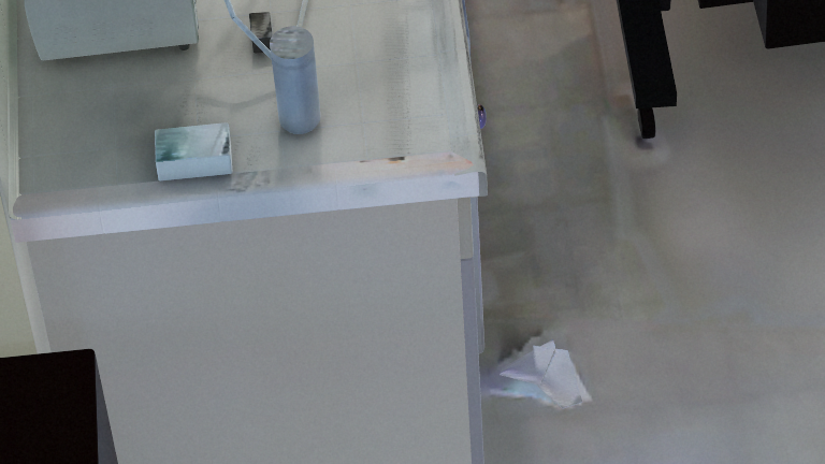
The longest visible dimension of the box near (176,151) is 0.1 metres.
In this image, the depth of the drawer near (464,241) is roughly 4.2 metres.
The range from the camera to the cylindrical container near (301,67) is 4.0 metres.
